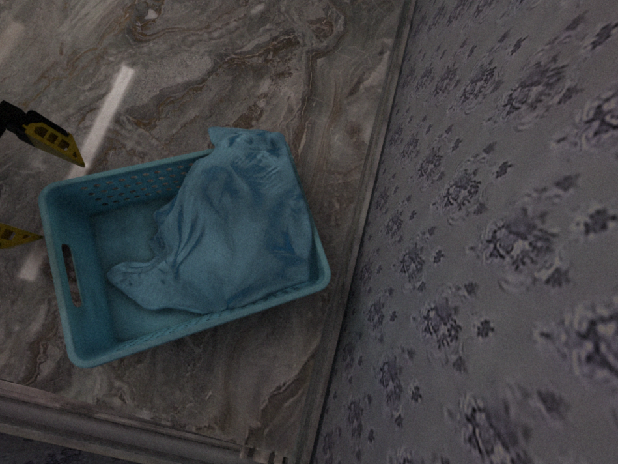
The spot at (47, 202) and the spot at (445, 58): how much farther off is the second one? Roughly 0.064 m farther from the camera.
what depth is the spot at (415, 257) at Roughly 0.315 m.
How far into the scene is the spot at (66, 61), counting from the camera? Estimated at 0.462 m.
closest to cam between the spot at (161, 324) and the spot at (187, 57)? Going with the spot at (161, 324).
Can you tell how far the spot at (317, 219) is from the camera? The spot at (317, 219) sits about 0.482 m away.
